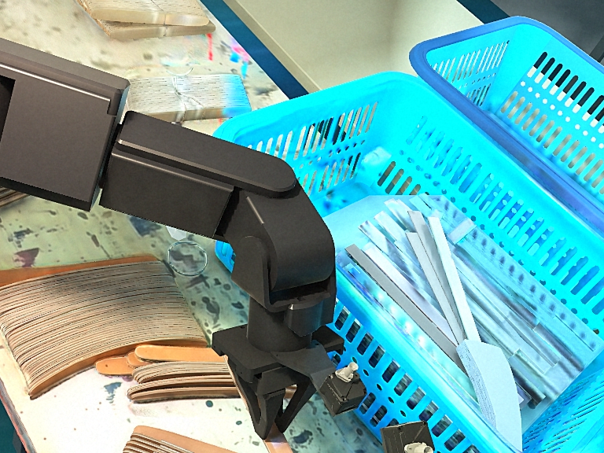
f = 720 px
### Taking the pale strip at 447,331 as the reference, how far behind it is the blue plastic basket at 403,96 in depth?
approximately 23.9 centimeters

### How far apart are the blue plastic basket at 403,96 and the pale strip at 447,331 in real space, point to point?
approximately 38.3 centimeters

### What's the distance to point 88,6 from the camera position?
approximately 112.4 centimeters

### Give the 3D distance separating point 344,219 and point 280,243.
approximately 42.0 centimeters

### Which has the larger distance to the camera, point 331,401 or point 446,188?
point 446,188

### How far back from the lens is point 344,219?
approximately 97.6 centimeters

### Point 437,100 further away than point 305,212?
yes

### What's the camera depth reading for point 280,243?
approximately 56.3 centimeters

